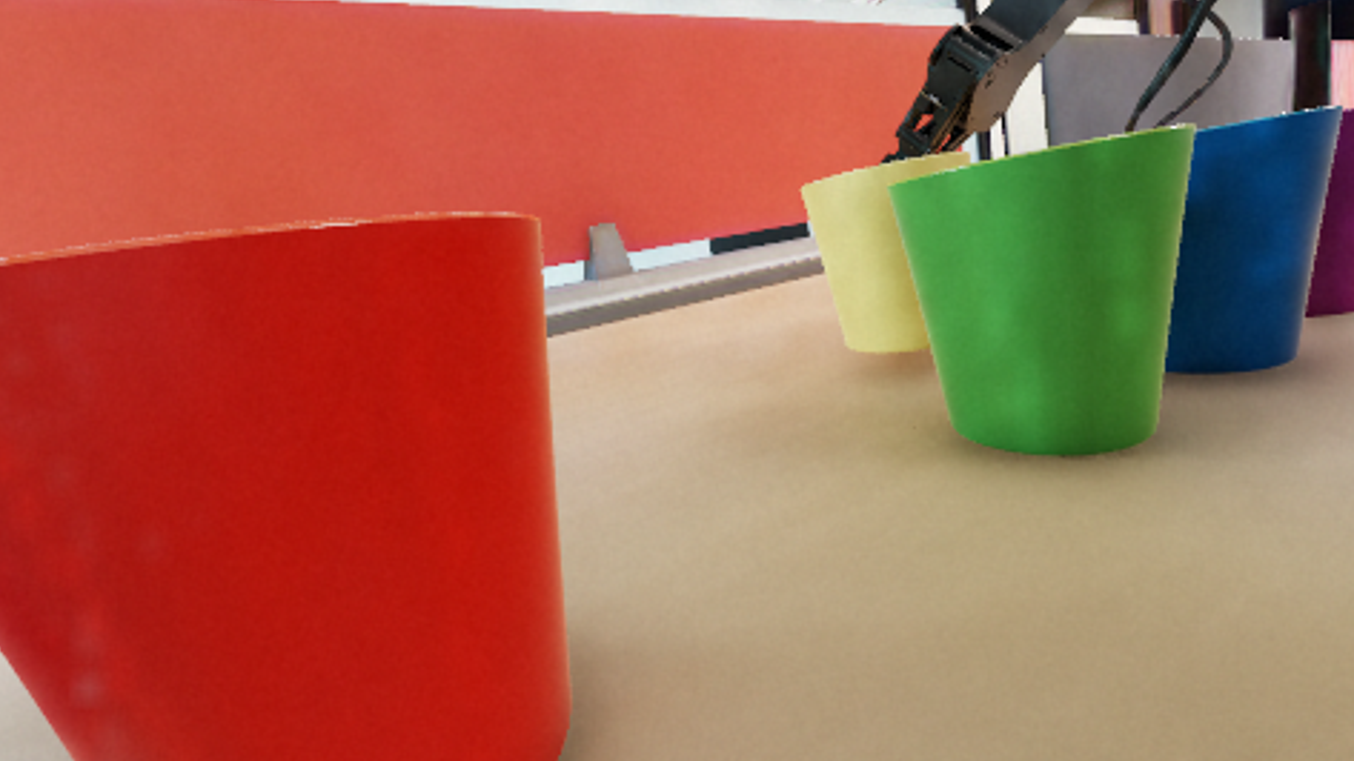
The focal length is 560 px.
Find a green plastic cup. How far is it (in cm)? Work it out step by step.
Location: (1063, 324)
Edges: (1039, 149), (1100, 454)
Apparent span = sqrt((1100 - 1039)^2 + (454 - 149)^2) = 311 px
Real span ≈ 8.2 cm
Depth = focal length * real span / apparent span = 560 * 8.2 / 311 = 14.8 cm
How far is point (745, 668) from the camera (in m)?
0.097
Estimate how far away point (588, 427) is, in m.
0.255
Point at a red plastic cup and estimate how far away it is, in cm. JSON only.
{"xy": [347, 570], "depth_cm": 5.6}
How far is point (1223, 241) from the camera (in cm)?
17.5
